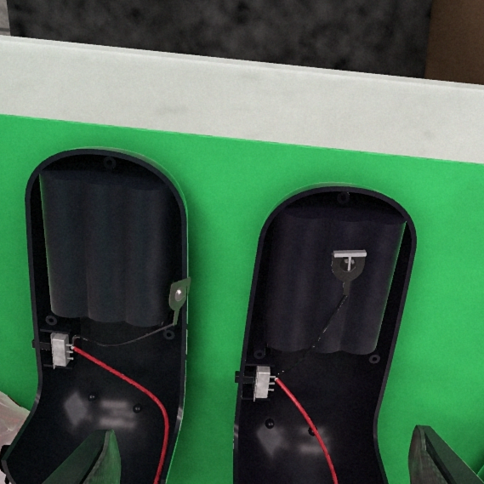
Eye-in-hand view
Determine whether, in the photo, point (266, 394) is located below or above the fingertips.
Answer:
above
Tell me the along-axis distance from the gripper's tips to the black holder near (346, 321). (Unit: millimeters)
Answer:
58mm
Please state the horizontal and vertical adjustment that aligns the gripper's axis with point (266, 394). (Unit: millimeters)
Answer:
left: 1mm, down: 41mm
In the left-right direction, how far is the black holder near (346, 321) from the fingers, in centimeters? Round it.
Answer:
right: 3cm
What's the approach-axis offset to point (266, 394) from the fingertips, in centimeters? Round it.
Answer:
6cm
